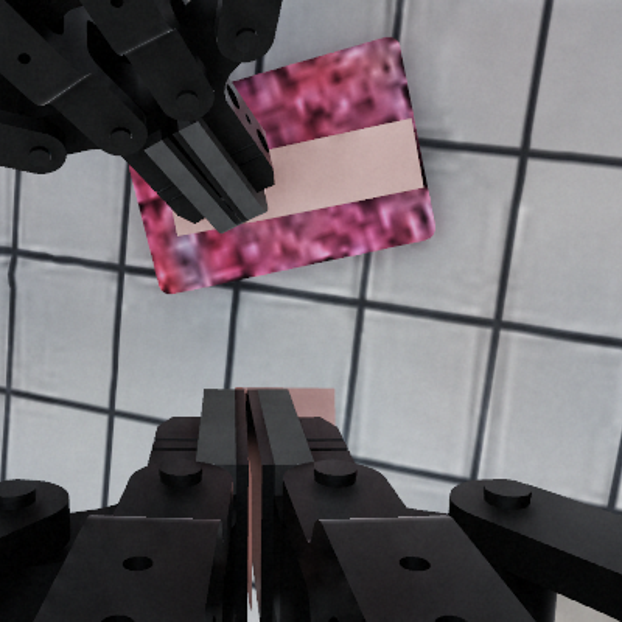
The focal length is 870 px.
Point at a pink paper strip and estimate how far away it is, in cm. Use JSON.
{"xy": [305, 162], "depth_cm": 24.6}
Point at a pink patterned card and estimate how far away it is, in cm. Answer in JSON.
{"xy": [345, 81], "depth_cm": 24.2}
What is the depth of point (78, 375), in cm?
28.4
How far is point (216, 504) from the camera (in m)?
0.093
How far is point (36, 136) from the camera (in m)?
0.192
